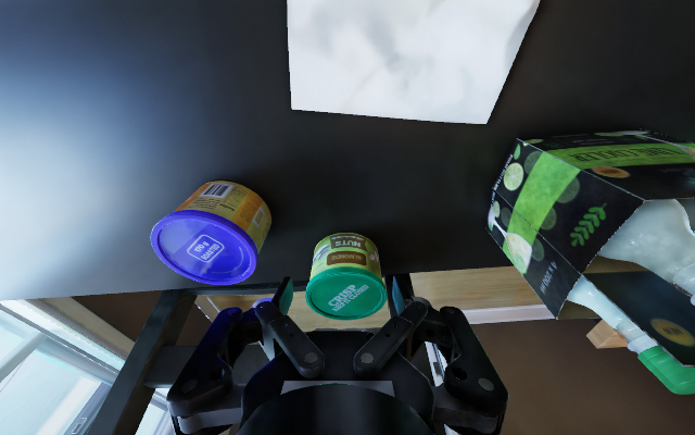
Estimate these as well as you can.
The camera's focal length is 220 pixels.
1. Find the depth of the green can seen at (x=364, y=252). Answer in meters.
0.246 m
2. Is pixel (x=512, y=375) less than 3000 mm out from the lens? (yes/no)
yes
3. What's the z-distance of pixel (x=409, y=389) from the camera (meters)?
0.095 m
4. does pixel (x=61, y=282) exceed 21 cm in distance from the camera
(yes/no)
yes
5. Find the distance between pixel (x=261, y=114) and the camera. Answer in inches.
7.5 in
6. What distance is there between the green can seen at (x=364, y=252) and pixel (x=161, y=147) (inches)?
8.7 in
